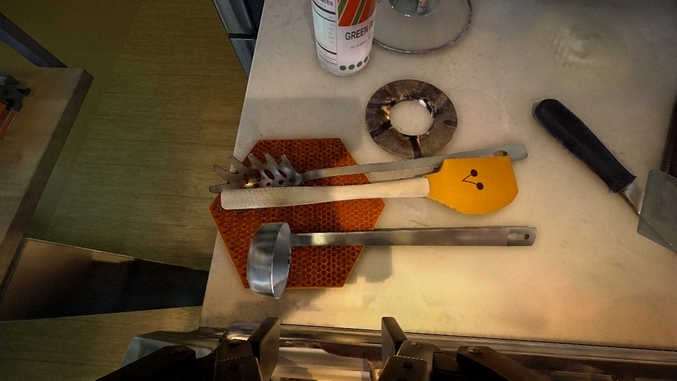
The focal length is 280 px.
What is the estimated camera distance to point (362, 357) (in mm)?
227

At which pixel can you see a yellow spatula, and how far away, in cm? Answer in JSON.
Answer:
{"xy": [484, 188], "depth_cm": 30.7}

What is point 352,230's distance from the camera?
30.0cm

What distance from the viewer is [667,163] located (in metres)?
0.317

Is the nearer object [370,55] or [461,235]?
[461,235]

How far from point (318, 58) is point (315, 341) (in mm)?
337

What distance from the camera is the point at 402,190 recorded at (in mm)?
284

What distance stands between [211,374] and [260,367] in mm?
23

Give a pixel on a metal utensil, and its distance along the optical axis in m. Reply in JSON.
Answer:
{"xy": [270, 278], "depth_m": 0.222}

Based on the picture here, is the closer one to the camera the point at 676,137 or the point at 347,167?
the point at 347,167

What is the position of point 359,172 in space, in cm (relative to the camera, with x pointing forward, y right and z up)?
(29.1, 2.2, 1.9)

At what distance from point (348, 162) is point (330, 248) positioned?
0.334 ft

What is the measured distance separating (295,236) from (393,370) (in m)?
0.217

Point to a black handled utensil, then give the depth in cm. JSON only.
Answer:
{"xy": [552, 114], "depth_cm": 32.7}

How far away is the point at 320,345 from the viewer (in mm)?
236

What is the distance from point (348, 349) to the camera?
0.232 meters

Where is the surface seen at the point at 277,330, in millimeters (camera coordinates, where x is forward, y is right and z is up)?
(140, -31, -70)

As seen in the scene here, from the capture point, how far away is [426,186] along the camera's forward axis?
29.0 centimetres

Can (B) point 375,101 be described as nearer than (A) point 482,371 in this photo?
No

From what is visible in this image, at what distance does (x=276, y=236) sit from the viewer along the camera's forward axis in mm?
232

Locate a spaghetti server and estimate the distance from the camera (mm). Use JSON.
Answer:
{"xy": [513, 150], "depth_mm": 326}
